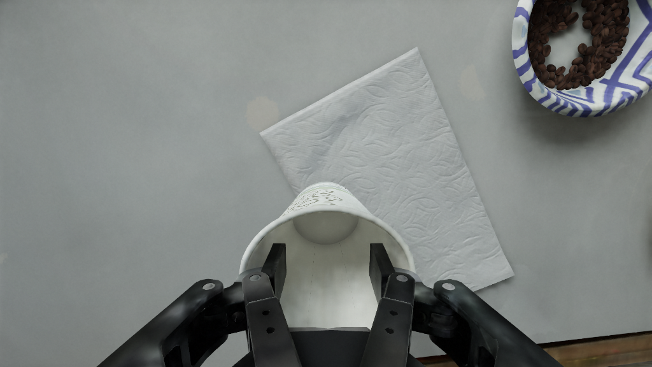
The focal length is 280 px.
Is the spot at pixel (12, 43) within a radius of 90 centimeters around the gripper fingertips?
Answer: yes
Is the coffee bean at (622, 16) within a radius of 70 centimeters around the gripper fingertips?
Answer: yes
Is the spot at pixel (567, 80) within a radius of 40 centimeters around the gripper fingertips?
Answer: yes
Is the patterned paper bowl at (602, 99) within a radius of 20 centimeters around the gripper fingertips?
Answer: no
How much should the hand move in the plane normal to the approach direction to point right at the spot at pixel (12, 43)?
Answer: 30.5 centimeters left, 15.4 centimeters up
